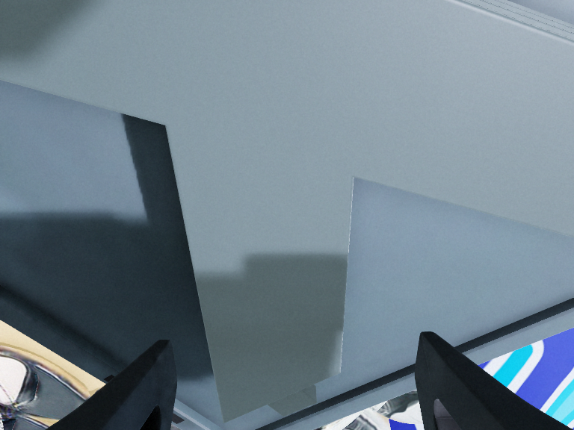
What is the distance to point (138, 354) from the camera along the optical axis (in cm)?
16.2

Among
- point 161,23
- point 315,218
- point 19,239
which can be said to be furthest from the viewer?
point 19,239

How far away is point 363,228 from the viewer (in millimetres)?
129

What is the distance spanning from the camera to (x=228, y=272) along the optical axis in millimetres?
99

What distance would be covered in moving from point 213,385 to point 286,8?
142 mm

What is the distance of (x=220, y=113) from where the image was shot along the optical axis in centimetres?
7.8

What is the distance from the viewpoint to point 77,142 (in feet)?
0.38

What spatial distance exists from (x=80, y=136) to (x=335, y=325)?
0.247 feet

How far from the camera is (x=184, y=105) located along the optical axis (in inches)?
3.05

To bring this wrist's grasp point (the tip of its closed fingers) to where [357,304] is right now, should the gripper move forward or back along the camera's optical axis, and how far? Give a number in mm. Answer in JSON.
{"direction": "forward", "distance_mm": 34}

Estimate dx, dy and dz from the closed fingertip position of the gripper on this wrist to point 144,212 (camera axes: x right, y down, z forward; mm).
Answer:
(-40, -35, 13)

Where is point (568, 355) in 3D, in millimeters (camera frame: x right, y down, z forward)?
(255, 128, 428)

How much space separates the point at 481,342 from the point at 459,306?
0.02 m

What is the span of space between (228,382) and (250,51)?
0.09m

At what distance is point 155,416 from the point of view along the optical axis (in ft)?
0.34

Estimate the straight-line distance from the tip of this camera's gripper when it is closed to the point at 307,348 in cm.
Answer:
0.4

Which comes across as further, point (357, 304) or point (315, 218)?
point (357, 304)

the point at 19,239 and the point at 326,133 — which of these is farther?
the point at 19,239

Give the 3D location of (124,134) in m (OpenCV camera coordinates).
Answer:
(-0.039, -0.019, 0.113)

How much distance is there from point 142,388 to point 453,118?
0.247 ft

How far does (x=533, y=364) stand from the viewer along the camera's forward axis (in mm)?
427

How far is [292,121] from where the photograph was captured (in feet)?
0.26

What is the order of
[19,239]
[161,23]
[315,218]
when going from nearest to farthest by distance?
[161,23]
[315,218]
[19,239]

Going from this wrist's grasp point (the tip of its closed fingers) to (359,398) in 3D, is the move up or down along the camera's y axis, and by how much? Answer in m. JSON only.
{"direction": "down", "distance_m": 0.033}

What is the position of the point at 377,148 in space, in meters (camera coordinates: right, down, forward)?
(0.016, -0.012, 0.082)

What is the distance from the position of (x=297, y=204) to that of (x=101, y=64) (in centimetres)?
4.1

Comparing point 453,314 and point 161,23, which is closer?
point 161,23
